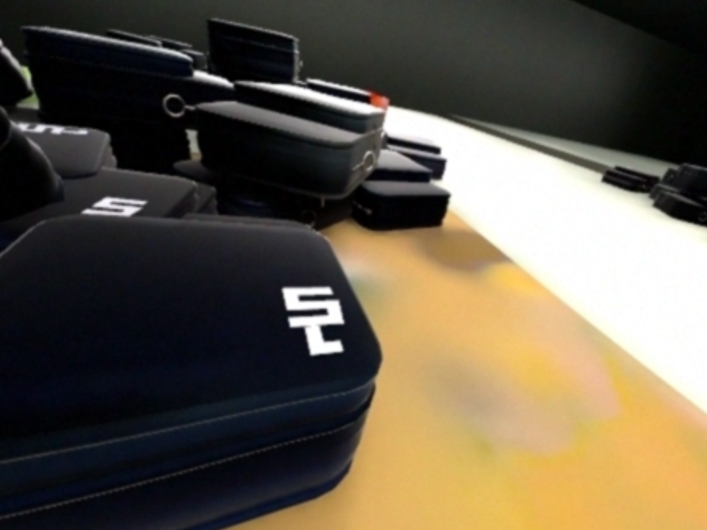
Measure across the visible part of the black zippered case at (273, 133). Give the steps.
Real size ≈ 15.9 cm
Opposite edges: (197, 114), (376, 159)
Apparent size = √((376 − 197)² + (159 − 114)²) = 185 px
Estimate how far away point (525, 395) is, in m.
0.211
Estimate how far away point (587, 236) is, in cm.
57.5
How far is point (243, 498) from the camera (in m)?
0.114
